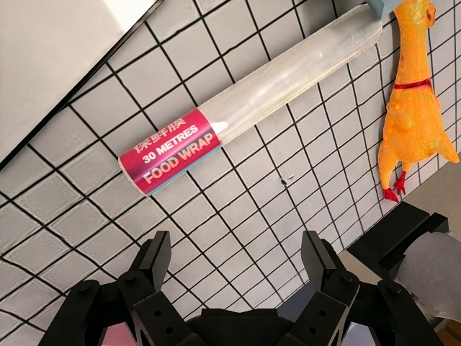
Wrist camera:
**In the image from the wrist camera, what shift lines the gripper up on the orange rubber chicken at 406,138?**
Slide 24.0 cm right and 2.3 cm up.

**How far do I shift left or right to line up with the point at 16,20?**
16.2 cm left or so.

**From the tips of the fingers, how far forward along the approach axis is the plastic wrap roll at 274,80?**
11.4 cm along the approach axis.

**In this picture, the plastic wrap roll is left of the gripper or right?**
Right, judging by the image.

**right shift needed to reach the point at 247,83? Answer yes or no.**
Yes

**Measure the sideways offset of the point at 264,163 from the jaws.**
Something like 4.0 cm right.

